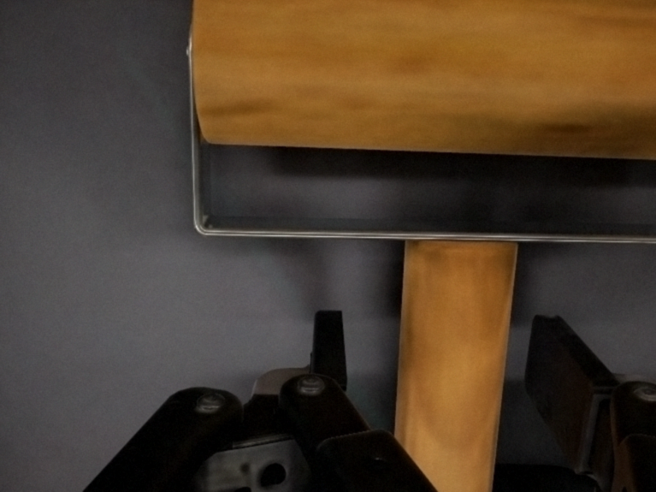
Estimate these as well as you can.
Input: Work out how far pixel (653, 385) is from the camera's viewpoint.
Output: 12.3 cm.
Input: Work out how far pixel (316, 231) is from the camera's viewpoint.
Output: 14.4 cm.
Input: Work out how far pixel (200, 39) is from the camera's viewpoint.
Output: 12.1 cm.
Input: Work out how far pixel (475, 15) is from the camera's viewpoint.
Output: 12.2 cm.
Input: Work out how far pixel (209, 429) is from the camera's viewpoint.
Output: 10.6 cm.
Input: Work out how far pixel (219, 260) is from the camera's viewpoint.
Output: 17.4 cm.
